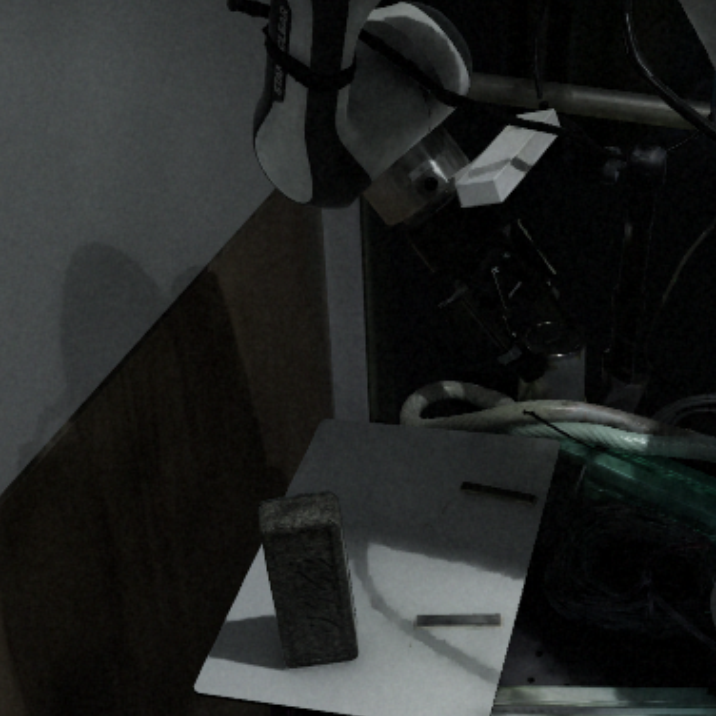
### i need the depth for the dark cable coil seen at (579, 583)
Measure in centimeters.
105.7cm

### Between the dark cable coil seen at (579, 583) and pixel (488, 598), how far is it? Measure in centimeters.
9.2cm

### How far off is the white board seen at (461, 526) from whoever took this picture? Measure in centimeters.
106.5cm

